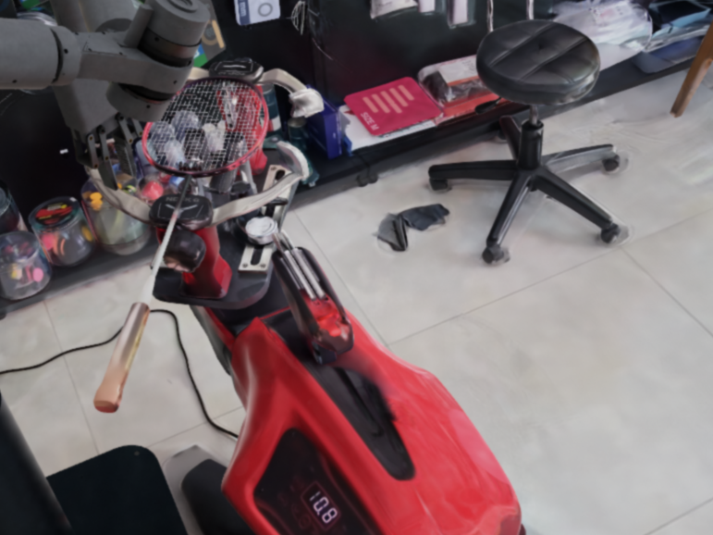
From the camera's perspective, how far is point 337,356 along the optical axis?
1339mm

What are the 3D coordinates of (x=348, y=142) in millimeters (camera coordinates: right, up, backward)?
(-27, 407, -3036)

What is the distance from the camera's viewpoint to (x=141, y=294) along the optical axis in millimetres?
1234

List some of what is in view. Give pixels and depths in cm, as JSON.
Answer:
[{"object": "black swivel stool", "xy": [559, 69], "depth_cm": 252.9}, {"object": "flat red package", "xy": [385, 109], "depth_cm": 309.3}]

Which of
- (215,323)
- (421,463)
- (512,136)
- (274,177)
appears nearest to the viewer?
(421,463)

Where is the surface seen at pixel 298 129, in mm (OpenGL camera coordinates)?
(-188, 448, -3033)

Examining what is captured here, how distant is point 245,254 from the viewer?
1.54 m

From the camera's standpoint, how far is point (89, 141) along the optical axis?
126.4 cm

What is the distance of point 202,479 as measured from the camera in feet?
7.31

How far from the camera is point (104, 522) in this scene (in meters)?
1.93

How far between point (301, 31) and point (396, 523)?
6.686ft

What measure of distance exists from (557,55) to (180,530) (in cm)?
159.5

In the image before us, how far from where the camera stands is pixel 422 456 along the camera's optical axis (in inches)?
48.11

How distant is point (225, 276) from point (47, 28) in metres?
0.72

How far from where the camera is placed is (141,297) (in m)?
1.23

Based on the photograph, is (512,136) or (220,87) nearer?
(220,87)

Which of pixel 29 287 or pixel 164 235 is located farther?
pixel 29 287

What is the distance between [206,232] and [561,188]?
1.66 meters
